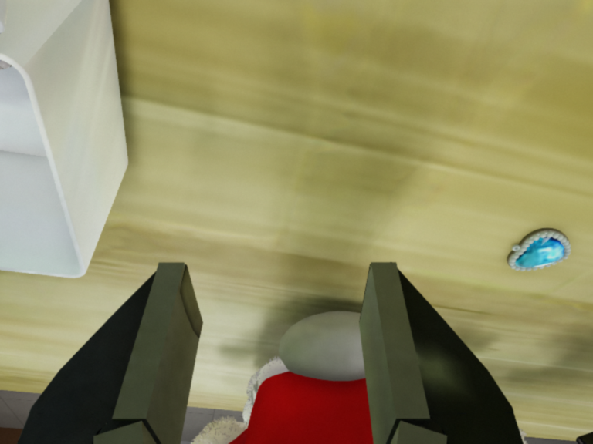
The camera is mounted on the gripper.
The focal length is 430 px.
**Question:** does the blue pendant located at (x=543, y=240) exceed 13 in in distance from the camera
Write 1 for yes and 0 for no.
**Answer:** 0

**Question:** From the camera, how far is the point at (x=412, y=0) (inches)?
**Answer:** 5.6

**Question:** Depth estimate for the point at (x=167, y=271), please. Report lengths in inches.
**Answer:** 3.9

**Question:** For this image, is the point at (x=575, y=85) less than 4 in away from the camera? Write 1 for yes and 0 for no.
**Answer:** 0

